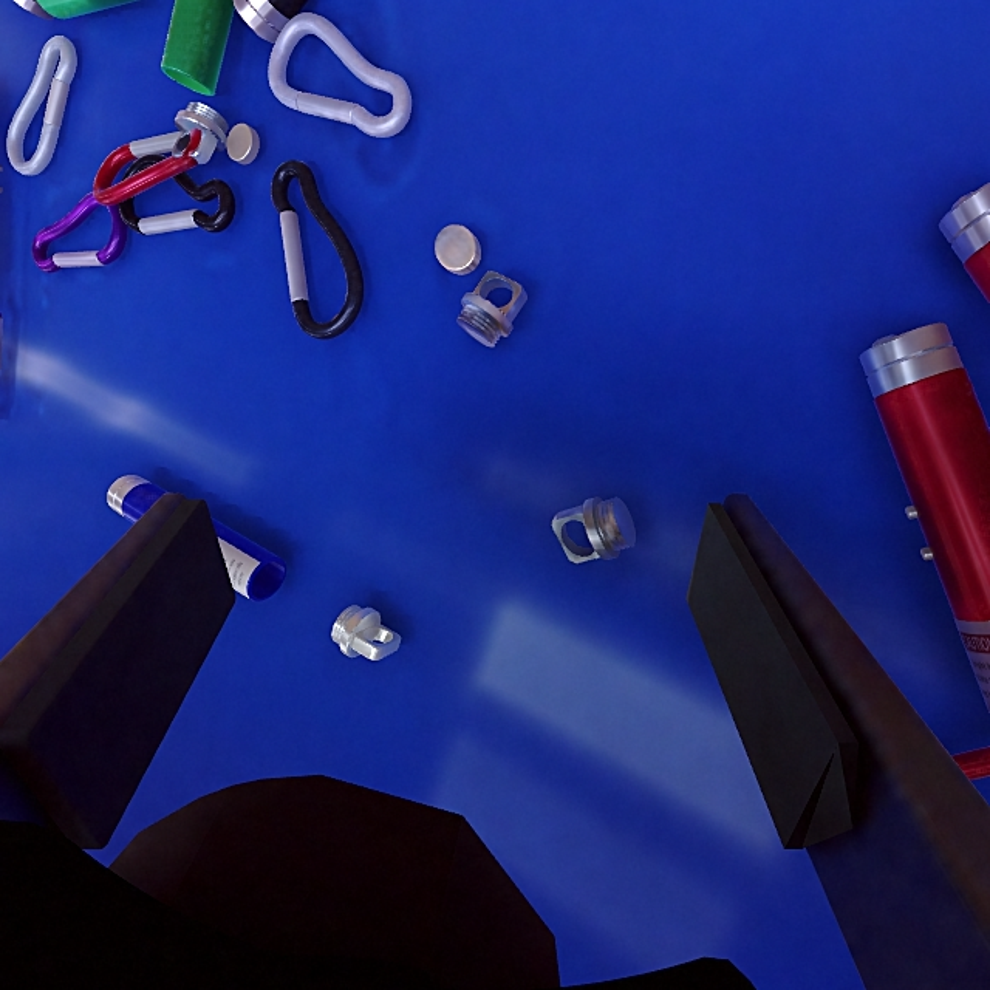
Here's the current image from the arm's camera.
| the white carabiner @ (277, 79) forward offset from the jaw tips along the approach axis (millimeters) | 106 |
| forward distance from the jaw tips along the approach axis to the loose silver cap @ (604, 517) (millimeters) | 16 |
| forward fingertip travel left to the violet carabiner @ (42, 251) (millimeters) | 132 |
| fingertip plane to the black carabiner @ (299, 288) (millimeters) | 78 |
